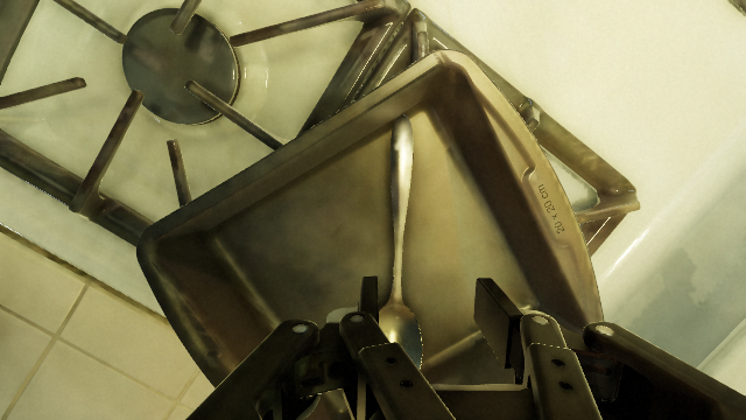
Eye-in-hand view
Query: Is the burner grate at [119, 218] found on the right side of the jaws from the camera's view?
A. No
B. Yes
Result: A.
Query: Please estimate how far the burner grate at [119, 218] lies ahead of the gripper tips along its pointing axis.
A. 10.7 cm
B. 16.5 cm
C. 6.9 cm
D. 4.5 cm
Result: A.
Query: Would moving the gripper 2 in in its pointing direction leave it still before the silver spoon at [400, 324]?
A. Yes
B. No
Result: A.
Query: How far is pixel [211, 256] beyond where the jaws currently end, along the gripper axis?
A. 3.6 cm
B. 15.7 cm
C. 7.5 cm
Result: C.
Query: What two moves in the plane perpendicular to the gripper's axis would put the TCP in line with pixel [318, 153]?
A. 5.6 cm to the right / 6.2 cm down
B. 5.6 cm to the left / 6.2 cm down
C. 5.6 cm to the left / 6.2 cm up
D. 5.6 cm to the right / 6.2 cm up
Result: C.
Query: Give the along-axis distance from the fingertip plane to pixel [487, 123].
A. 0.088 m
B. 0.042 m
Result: B.
